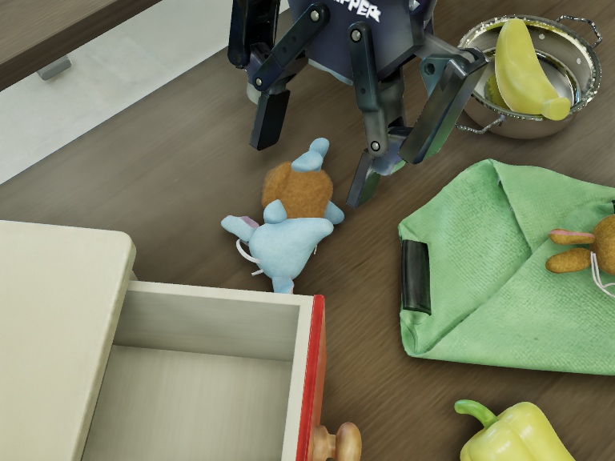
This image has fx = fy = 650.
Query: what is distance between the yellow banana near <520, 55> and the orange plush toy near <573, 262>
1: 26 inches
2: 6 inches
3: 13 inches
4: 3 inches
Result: 2
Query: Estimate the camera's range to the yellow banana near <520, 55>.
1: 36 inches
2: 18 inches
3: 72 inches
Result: 2
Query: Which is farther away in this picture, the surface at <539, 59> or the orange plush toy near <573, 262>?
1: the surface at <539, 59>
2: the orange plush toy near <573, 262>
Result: 1
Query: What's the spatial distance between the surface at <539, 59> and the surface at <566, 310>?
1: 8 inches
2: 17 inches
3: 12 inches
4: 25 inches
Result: 1
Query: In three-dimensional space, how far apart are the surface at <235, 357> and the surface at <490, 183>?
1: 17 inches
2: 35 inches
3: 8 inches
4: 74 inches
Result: 3
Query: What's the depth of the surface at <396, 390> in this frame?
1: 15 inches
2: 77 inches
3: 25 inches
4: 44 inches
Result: 1
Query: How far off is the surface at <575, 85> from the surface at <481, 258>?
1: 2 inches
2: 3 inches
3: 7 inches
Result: 3
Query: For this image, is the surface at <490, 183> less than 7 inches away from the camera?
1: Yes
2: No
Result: 2
